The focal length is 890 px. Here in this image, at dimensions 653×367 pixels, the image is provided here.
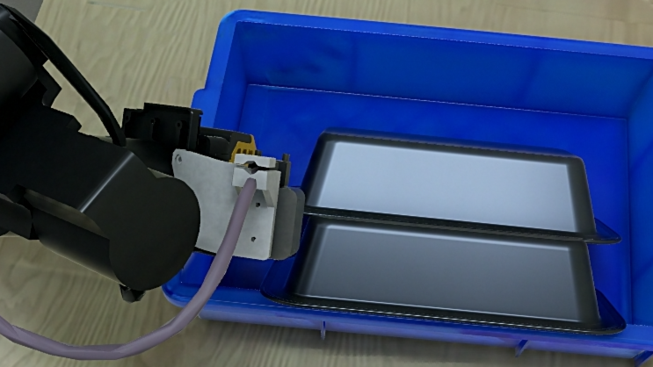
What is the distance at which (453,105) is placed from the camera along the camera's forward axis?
2.560 ft

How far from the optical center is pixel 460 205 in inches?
24.39

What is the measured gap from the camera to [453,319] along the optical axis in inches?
22.97

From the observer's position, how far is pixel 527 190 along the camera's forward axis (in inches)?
24.39

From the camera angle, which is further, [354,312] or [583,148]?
[583,148]

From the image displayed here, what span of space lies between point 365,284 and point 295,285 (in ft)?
0.15

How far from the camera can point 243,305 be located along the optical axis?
61.0 cm

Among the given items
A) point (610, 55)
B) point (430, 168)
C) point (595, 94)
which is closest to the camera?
point (430, 168)

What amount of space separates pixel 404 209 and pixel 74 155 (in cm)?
26.8

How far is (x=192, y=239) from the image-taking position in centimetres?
44.9

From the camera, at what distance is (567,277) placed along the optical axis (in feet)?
1.94

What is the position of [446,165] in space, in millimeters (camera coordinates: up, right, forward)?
(13, 85, 625)

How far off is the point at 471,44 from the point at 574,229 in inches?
7.19

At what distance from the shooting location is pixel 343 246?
60.0 centimetres

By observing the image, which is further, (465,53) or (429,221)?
(465,53)

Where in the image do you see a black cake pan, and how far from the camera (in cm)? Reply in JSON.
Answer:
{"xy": [418, 195], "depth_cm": 62.2}

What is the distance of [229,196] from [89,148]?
0.11 m

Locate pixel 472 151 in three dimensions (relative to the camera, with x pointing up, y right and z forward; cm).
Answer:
(2.3, 10.4, 62.6)
